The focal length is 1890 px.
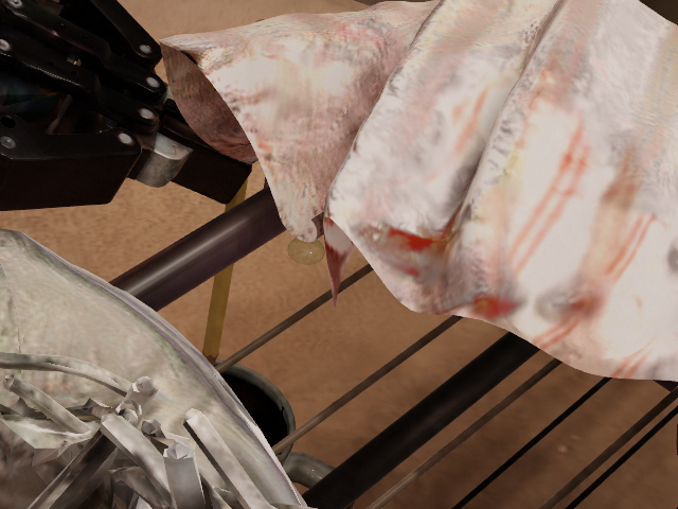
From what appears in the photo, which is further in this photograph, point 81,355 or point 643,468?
point 643,468

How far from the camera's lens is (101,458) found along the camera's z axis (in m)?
0.320

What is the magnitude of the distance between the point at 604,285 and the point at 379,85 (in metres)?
0.107

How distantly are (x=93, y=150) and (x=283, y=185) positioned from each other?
0.470ft

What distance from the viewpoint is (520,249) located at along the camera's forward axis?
45.9 centimetres

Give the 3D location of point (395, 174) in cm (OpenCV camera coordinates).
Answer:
(1.4, -2.0, 48.0)

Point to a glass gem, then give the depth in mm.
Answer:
[297,255], 1005 mm

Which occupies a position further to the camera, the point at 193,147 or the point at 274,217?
the point at 193,147

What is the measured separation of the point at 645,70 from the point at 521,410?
45.3 centimetres

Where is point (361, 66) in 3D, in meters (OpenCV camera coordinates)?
(0.006, -0.053, 0.537)

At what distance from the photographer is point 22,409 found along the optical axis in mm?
412

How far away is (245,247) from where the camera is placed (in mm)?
544

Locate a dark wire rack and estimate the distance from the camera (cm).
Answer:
(393, 445), 72.3 cm

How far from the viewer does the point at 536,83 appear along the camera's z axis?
48.9 cm

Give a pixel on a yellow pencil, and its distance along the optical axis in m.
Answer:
(218, 288), 0.740 m

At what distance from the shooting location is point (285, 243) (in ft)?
3.341

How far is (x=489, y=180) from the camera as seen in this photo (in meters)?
0.470

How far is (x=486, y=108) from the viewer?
501 millimetres

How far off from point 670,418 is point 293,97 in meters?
0.287

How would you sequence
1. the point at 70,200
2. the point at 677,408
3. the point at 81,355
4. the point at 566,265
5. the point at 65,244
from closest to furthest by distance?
the point at 81,355 < the point at 566,265 < the point at 70,200 < the point at 677,408 < the point at 65,244
